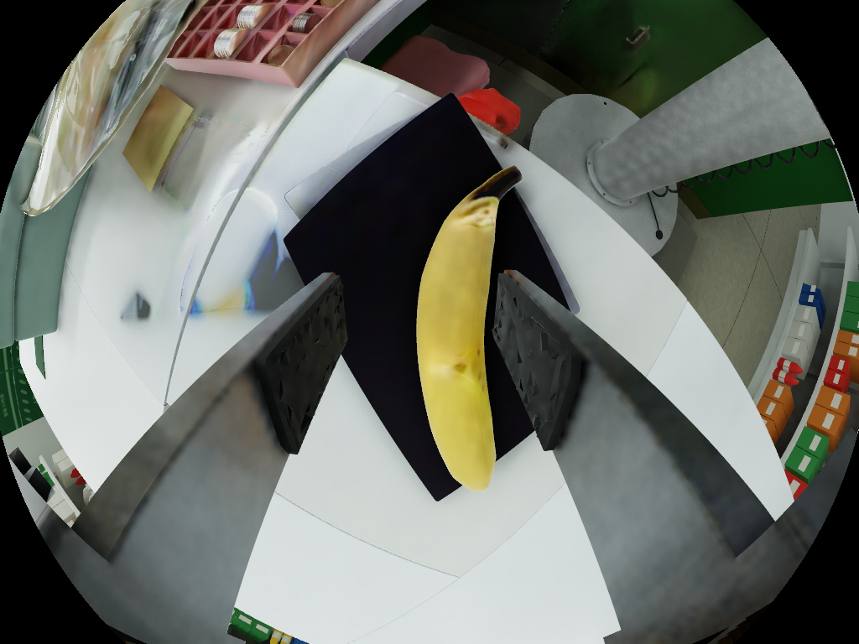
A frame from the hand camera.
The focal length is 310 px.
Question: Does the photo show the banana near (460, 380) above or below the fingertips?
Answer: below

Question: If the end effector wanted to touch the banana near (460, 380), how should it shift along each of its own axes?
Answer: right 17 mm, down 42 mm, forward 21 mm

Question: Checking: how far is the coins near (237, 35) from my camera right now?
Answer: 109 mm

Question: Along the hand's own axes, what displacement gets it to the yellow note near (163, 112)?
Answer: left 220 mm, up 139 mm, forward 120 mm

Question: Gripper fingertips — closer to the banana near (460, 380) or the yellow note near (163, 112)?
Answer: the banana

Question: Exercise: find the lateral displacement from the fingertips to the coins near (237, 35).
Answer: left 124 mm

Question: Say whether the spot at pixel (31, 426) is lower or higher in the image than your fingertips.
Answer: lower

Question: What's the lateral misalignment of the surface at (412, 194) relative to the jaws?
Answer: left 4 mm

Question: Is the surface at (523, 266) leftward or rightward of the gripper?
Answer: right

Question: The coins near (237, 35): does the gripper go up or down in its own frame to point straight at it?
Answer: up

